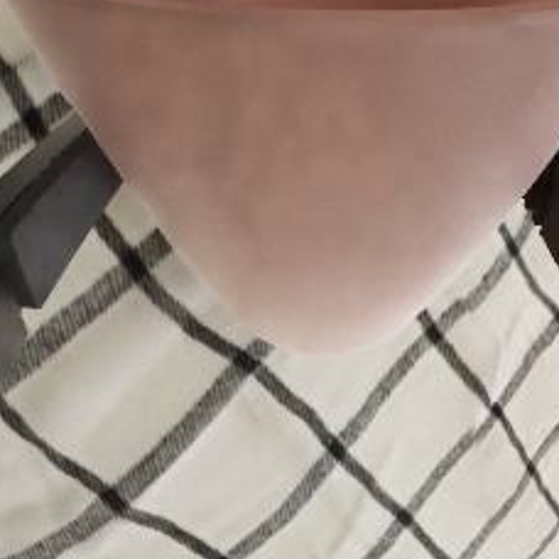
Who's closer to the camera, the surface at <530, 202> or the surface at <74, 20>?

The surface at <74, 20> is closest.

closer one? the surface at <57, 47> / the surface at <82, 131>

The surface at <57, 47> is nearer the lens.

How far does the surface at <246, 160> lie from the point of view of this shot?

About 36 millimetres from the camera.

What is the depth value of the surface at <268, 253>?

Depth: 55 millimetres.

